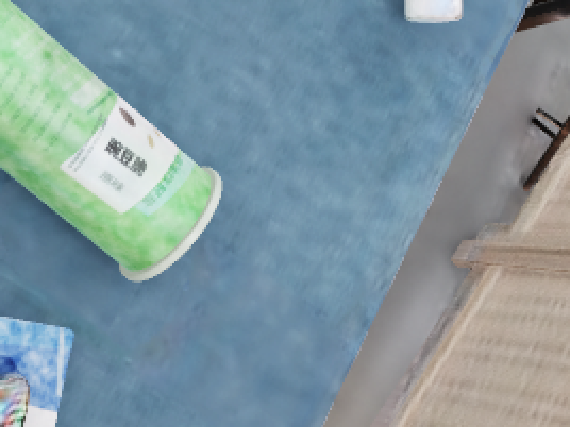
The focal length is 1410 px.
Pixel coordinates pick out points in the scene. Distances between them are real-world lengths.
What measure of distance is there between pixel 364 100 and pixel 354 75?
17 mm

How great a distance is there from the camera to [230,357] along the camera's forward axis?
2.584ft

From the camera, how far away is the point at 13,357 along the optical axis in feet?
2.364

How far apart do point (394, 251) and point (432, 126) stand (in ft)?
0.265

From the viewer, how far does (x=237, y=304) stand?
0.789 metres

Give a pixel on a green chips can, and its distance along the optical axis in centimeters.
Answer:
[156, 190], 68.9 centimeters

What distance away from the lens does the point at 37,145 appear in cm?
66.4

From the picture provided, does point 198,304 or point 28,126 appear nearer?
point 28,126

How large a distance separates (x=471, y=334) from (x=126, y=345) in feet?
3.232

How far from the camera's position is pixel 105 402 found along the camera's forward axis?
74.9 centimetres

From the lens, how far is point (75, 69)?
0.675 metres

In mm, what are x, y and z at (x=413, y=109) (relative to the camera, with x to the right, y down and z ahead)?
(78, -63, 849)

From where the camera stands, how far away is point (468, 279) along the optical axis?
1.770 m

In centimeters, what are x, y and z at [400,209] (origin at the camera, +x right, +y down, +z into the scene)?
(7.0, -0.3, 84.6)

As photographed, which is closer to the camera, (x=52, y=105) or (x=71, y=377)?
(x=52, y=105)

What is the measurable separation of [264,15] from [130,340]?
7.72 inches

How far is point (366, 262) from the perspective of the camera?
83.4 cm
